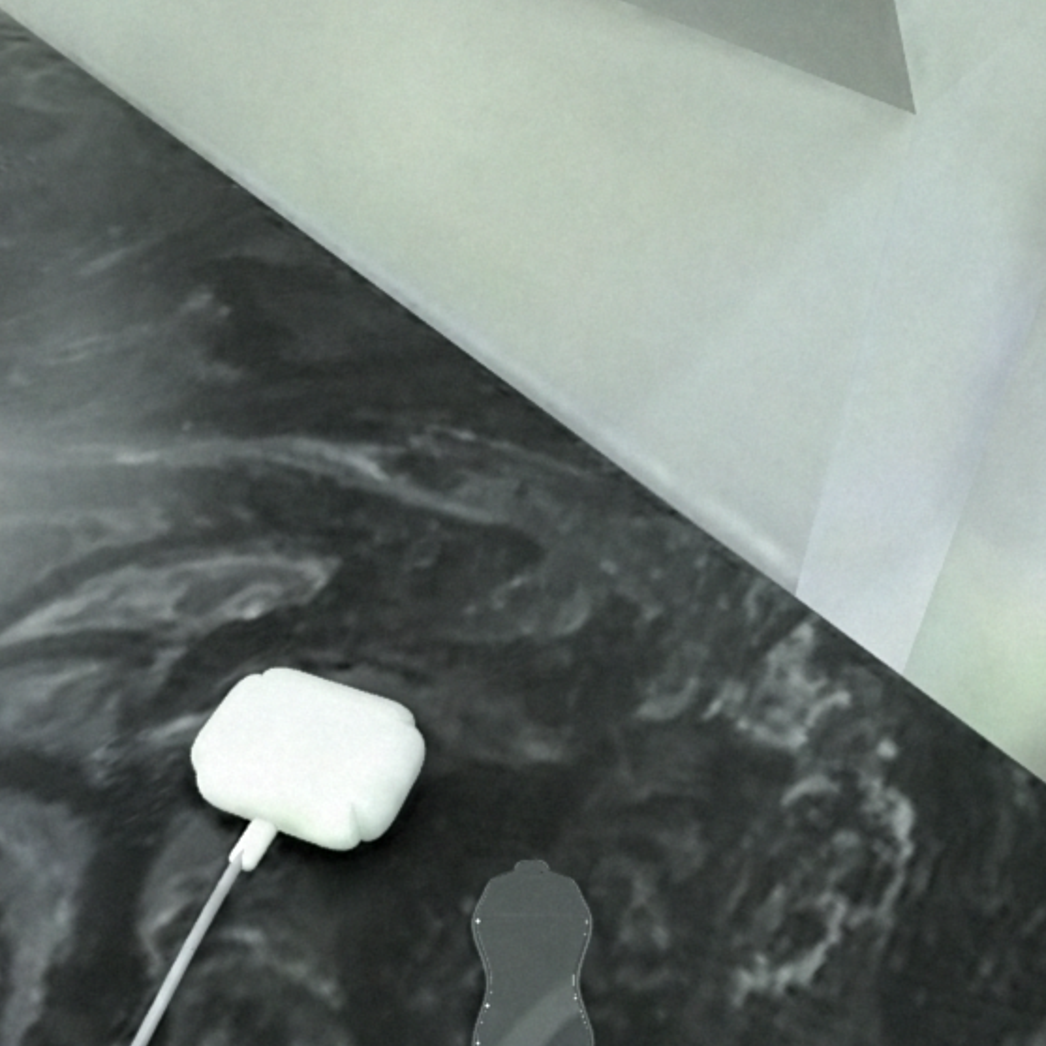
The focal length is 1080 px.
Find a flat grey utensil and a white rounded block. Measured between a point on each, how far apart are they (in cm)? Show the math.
Flat grey utensil: pixel (538, 954), depth: about 25.3 cm
White rounded block: pixel (333, 757), depth: about 28.3 cm
Gap across the image: about 6.6 cm
Depth gap = 28.3 - 25.3 = 3.0 cm
Total distance = sqrt(gap across the image^2 + depth gap^2) = sqrt(6.6^2 + 3.0^2) = 7.2 cm
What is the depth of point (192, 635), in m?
0.34
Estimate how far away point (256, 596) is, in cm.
35.5
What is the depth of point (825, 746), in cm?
31.2
